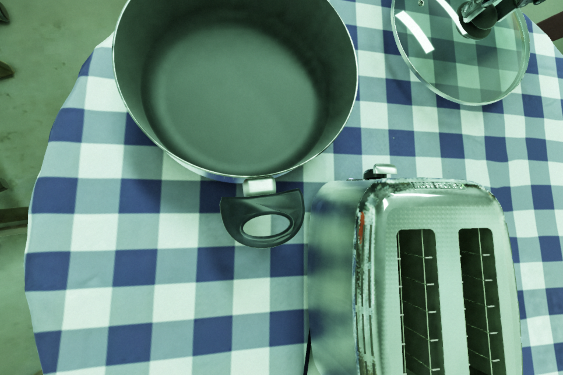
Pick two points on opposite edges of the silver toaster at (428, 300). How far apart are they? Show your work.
Real size ~ 20.9 cm
Opposite edges: (308, 310), (517, 293)
Size in the image = sqrt((517 - 308)**2 + (310 - 293)**2) = 210 px
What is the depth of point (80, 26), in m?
1.102
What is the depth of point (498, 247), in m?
0.297
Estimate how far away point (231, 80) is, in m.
0.444
